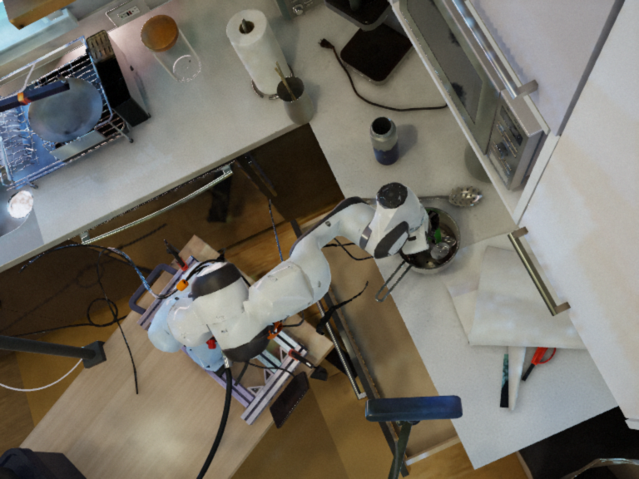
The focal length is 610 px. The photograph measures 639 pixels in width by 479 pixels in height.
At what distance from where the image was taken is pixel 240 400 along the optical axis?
1840 mm

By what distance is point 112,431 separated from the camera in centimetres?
192.2

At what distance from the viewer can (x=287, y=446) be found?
8.341 feet

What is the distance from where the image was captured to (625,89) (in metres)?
0.58

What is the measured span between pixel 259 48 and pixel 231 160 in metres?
0.41

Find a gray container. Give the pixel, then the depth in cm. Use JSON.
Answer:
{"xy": [302, 112], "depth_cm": 180.9}

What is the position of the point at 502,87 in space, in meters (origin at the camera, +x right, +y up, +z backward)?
(0.291, 0.241, -0.961)

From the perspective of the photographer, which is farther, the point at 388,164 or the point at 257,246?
the point at 257,246

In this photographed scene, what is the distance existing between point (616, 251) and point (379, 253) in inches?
26.27

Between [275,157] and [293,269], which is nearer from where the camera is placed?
[293,269]

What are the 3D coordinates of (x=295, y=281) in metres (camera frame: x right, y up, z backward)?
(-0.048, -0.086, -1.234)

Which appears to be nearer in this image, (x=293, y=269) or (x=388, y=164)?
(x=293, y=269)

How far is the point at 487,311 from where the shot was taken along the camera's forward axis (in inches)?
61.69

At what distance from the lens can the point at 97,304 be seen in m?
2.65

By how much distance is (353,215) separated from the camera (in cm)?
142.5

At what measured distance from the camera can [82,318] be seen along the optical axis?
286.2 centimetres

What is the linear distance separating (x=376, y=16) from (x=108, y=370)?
137.0cm

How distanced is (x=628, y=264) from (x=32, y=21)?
4.887 ft
